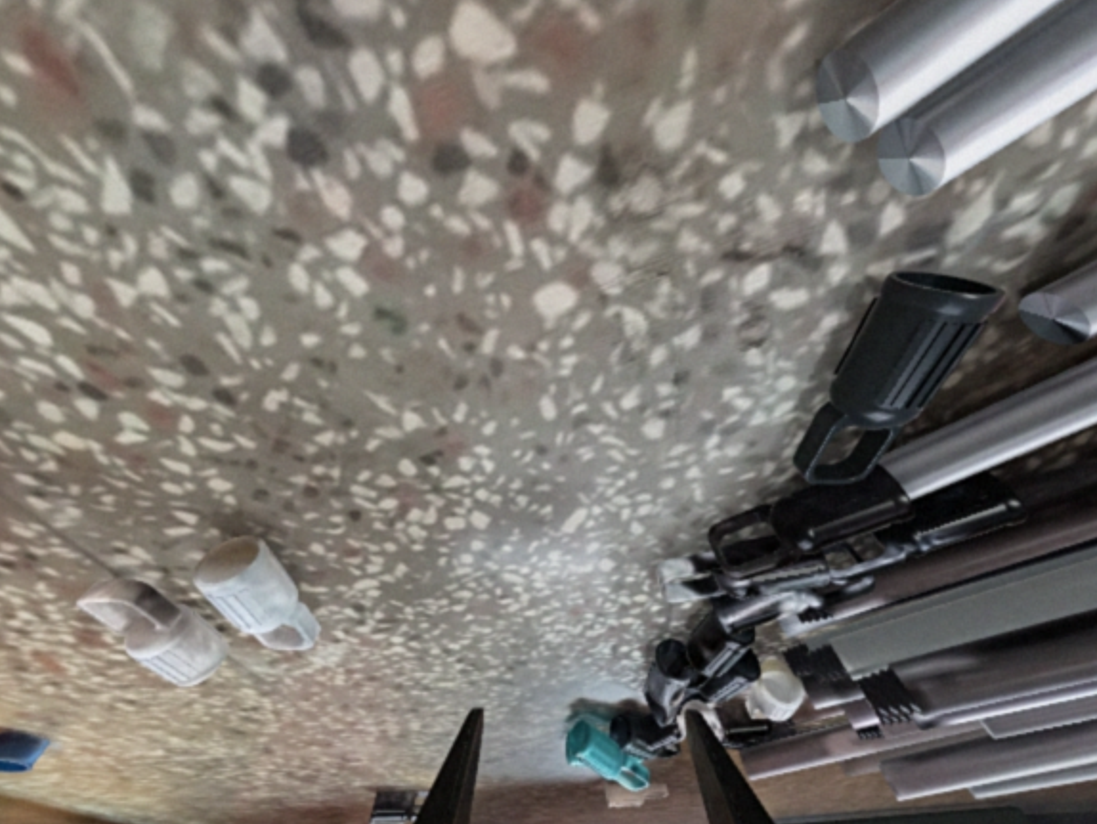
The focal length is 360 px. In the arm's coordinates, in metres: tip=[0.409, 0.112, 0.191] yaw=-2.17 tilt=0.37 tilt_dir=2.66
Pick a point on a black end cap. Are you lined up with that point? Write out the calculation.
Black end cap: at (897, 360)
Where the gripper would land: (562, 448)
Gap right in the picture ≈ 0.103 m
Gap up in the picture ≈ 0.053 m
Picture right, in the arm's axes = (cos(yaw), sin(yaw)) = (cos(-2.17), sin(-2.17)) = (-0.564, -0.826)
Picture up, in the arm's axes = (-sin(yaw), cos(yaw)) = (0.826, -0.564)
Move = gap right × picture right + gap up × picture up = 0.103 × (-0.564, -0.826) + 0.053 × (0.826, -0.564) = (-0.014, -0.115) m
Goal = tip + move = (0.409, 0.112) + (-0.014, -0.115) = (0.395, -0.003) m
Length of the move = √((-0.014)² + (-0.115)²) = 0.116 m
Lined up (within 0.02 m)? 0.116 ≥ 0.02, so no
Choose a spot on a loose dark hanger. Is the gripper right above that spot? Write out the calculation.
Loose dark hanger: at (669, 687)
Where the gripper would land: (562, 448)
Gap right in the picture ≈ 0.075 m
Gap up in the picture ≈ -0.198 m
Picture right, in the arm's axes = (cos(yaw), sin(yaw)) = (cos(-2.17), sin(-2.17)) = (-0.564, -0.826)
Picture up, in the arm's axes = (-sin(yaw), cos(yaw)) = (0.826, -0.564)
Move = gap right × picture right + gap up × picture up = 0.075 × (-0.564, -0.826) + (-0.198) × (0.826, -0.564) = (-0.206, 0.050) m
Goal = tip + move = (0.409, 0.112) + (-0.206, 0.050) = (0.203, 0.162) m
Length of the move = √((-0.206)² + 0.050²) = 0.212 m
Lined up (within 0.02 m)? 0.212 ≥ 0.02, so no
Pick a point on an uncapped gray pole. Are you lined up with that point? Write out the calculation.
Uncapped gray pole: at (922, 37)
Where the gripper would land: (562, 448)
Gap right in the picture ≈ 0.070 m
Gap up in the picture ≈ 0.126 m
Picture right, in the arm's axes = (cos(yaw), sin(yaw)) = (cos(-2.17), sin(-2.17)) = (-0.564, -0.826)
Picture up, in the arm's axes = (-sin(yaw), cos(yaw)) = (0.826, -0.564)
Move = gap right × picture right + gap up × picture up = 0.070 × (-0.564, -0.826) + 0.126 × (0.826, -0.564) = (0.065, -0.129) m
Goal = tip + move = (0.409, 0.112) + (0.065, -0.129) = (0.474, -0.017) m
Length of the move = √(0.065² + (-0.129)²) = 0.144 m
Lined up (within 0.02 m)? 0.144 ≥ 0.02, so no
